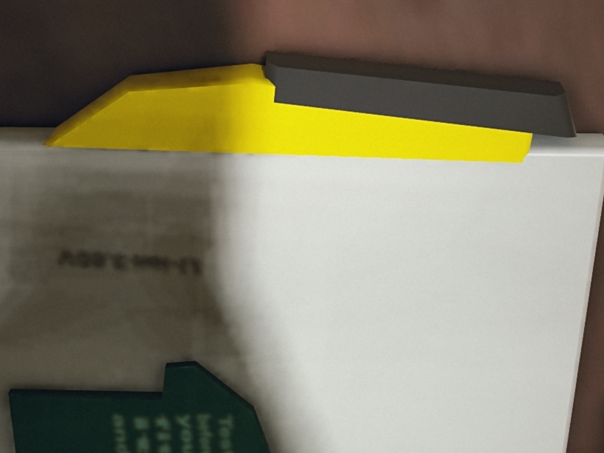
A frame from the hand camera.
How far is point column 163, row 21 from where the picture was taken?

10.1 cm

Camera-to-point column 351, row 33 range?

10.1 cm

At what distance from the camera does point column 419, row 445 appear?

11.9 cm

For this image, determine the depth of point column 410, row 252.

10.7 cm

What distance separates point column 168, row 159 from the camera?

10.2 cm

